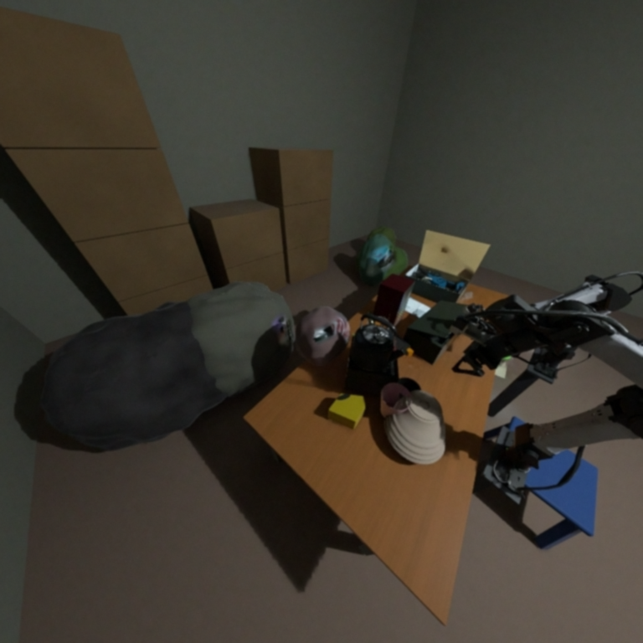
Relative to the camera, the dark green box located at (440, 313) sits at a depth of 105.8 cm.
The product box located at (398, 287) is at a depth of 104.9 cm.
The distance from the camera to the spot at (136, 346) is 85.0 cm.
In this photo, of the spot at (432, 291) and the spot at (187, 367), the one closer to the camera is the spot at (187, 367).
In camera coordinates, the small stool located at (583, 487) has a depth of 81.9 cm.
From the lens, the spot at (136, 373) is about 83.8 cm away.
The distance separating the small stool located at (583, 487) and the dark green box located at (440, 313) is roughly 84.0 cm.
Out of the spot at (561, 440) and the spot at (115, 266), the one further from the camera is the spot at (115, 266).
